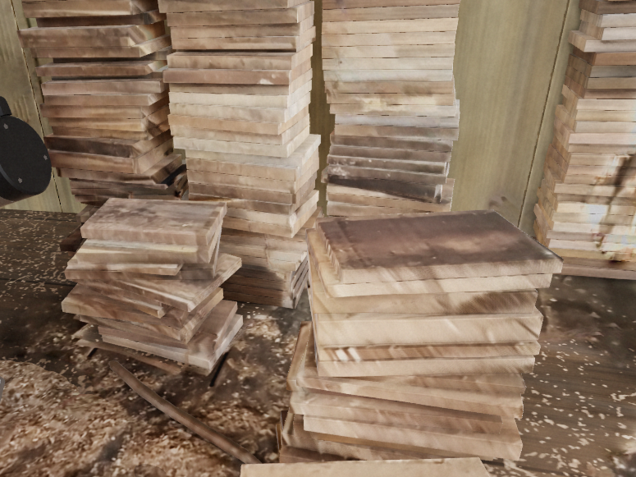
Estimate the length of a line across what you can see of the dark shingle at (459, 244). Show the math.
Real size ≈ 14.7 cm
Edge pixels: (325, 250), (537, 241)
Apparent size = √((537 − 325)² + (250 − 241)²) = 212 px
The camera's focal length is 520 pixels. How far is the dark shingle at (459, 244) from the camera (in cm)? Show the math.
Depth = focal length × real size / apparent size = 520 × 14.7 / 212 = 36.1 cm
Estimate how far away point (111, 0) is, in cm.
56.9
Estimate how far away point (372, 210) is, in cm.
68.4
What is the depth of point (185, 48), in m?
0.59
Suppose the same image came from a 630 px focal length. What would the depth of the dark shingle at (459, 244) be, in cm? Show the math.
Depth = focal length × real size / apparent size = 630 × 14.7 / 212 = 43.7 cm
